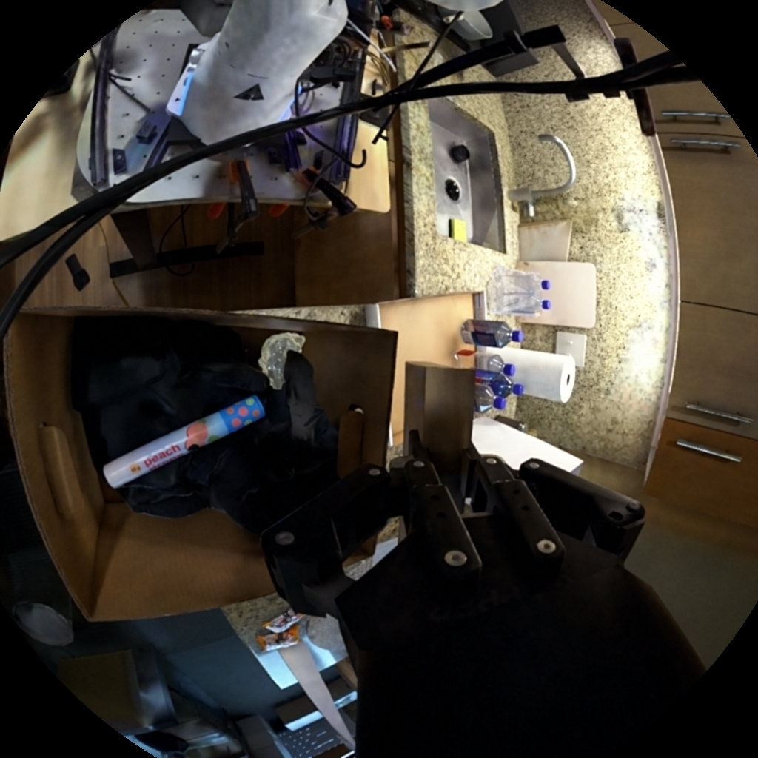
Prompt: You're trying to reach the clear plastic bag at (275, 372). Move left or right?
Response: Left

Prompt: To center the colourful candy tube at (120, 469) on the gripper's axis, what sideways and vertical motion is required? [inches]
Response: Left by 13.8 in, down by 3.7 in

Prompt: Please estimate how far the colourful candy tube lies ahead of the gripper tips along its pointing axis. [inches]
Response: 2.9 in

Prompt: How far does the hand need to go straight ahead to be even with the clear plastic bag at (275, 372)? [inches]
Response: 10.4 in

